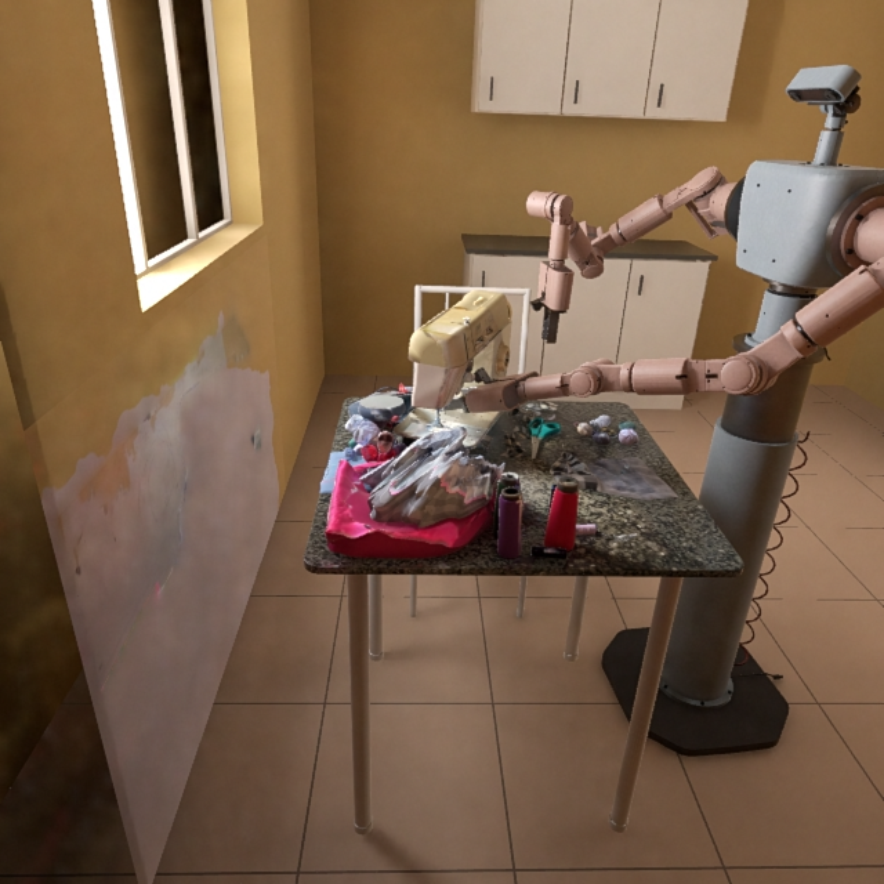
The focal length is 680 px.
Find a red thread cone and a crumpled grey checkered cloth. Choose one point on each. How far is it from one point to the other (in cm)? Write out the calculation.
Red thread cone: pixel (561, 515), depth ≈ 110.6 cm
Crumpled grey checkered cloth: pixel (434, 489), depth ≈ 110.7 cm
Gap in the image plane ≈ 21.1 cm
Depth gap = 110.7 - 110.6 = 0.1 cm
Distance = sqrt(gap in the image plane^2 + depth gap^2) = sqrt(21.1^2 + 0.1^2) = 21.1 cm
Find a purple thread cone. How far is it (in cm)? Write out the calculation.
Pixel: (508, 514)
Edge pixels: (509, 487), (509, 559)
Size in the image = 559 - 487 = 72 px
Actual size ≈ 11.8 cm
Distance from the camera = focal length * actual size / size in the image = 680 * 11.8 / 72 = 111.4 cm
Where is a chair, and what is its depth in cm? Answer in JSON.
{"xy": [526, 307], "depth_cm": 212.5}
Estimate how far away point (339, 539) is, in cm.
110.2
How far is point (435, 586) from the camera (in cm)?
228.7
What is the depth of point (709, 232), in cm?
176.1
